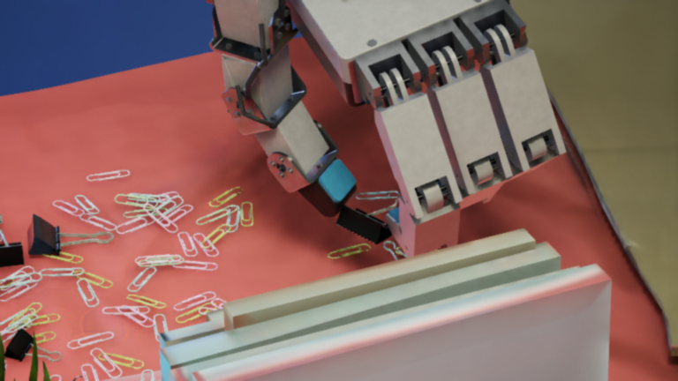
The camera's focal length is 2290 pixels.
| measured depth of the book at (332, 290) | 0.92 metres. |
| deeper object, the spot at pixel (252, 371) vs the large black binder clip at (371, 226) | The large black binder clip at (371, 226). |
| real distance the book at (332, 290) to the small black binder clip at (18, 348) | 0.39 metres. |
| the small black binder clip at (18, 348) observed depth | 1.27 metres. |
